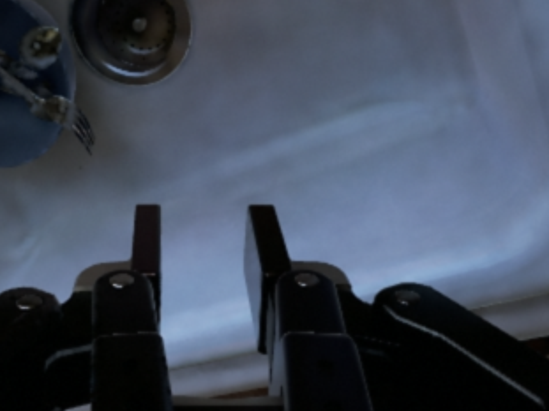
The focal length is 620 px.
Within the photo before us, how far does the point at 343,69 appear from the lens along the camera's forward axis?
0.551 meters

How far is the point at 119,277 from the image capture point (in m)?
0.122

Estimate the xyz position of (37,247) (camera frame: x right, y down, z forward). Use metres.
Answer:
(-0.259, 0.047, 0.650)

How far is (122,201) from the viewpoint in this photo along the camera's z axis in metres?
0.628

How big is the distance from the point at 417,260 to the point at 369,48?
8.29 inches

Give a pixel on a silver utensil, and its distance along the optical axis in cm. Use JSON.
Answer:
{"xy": [60, 106], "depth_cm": 51.3}

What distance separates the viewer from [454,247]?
1.338 feet

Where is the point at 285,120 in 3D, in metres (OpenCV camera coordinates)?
(0.008, -0.078, 0.577)

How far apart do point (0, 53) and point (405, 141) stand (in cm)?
36.0

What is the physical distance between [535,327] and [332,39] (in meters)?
0.269

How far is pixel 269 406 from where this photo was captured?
0.325 feet

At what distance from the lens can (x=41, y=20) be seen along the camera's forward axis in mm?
482

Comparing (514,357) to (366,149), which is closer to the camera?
(514,357)

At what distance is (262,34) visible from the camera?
0.542 metres

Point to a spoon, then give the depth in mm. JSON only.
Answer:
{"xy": [37, 43], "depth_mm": 484}

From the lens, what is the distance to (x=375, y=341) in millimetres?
123

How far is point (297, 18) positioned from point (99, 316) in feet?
1.514
